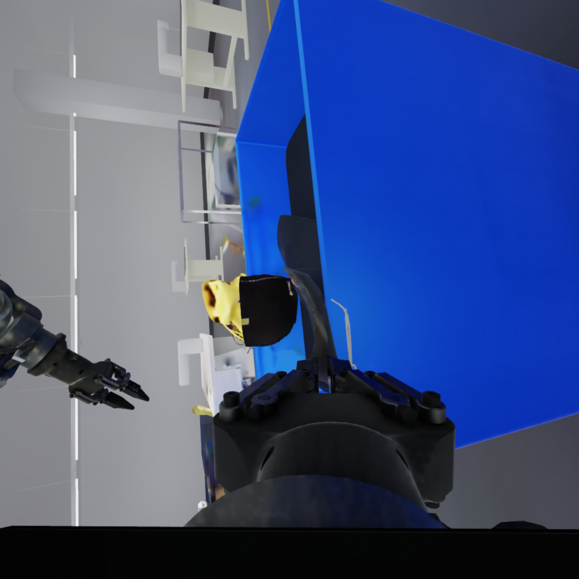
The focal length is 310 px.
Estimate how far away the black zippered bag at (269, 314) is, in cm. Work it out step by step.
True span ~ 17.1 cm
Edge pixels: (267, 274), (272, 344)
Span in the image = sqrt((272 - 267)**2 + (344 - 274)**2) = 70 px
Distance = focal length * true span / span in the image = 310 * 17.1 / 70 = 75.7 cm
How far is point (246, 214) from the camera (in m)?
0.816
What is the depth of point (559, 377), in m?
0.497
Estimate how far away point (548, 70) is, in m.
0.633
